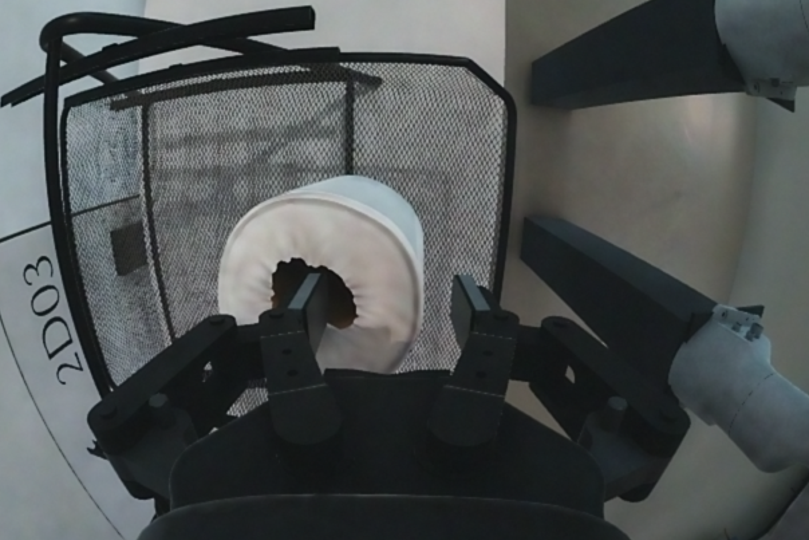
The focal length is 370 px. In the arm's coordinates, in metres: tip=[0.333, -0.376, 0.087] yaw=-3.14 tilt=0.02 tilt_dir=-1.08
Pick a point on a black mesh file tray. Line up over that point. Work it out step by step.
Black mesh file tray: pixel (418, 58)
Going straight down, the gripper lands at: (392, 237)
Gap right in the picture ≈ 0.013 m
Gap up in the picture ≈ 0.114 m
Picture right, in the arm's axes = (cos(yaw), sin(yaw)) = (cos(-3.14), sin(-3.14)) = (-1.000, -0.002)
Picture up, in the arm's axes = (-sin(yaw), cos(yaw)) = (0.002, -1.000)
Move = gap right · picture right + gap up · picture up = 0.013 · (-1.000, -0.002) + 0.114 · (0.002, -1.000) = (-0.013, -0.114) m
Goal = tip + move = (0.333, -0.376) + (-0.013, -0.114) = (0.320, -0.490) m
Distance to move = √((-0.013)² + (-0.114)²) = 0.115 m
Lined up before the move (within 0.02 m)? 0.115 ≥ 0.02, so no
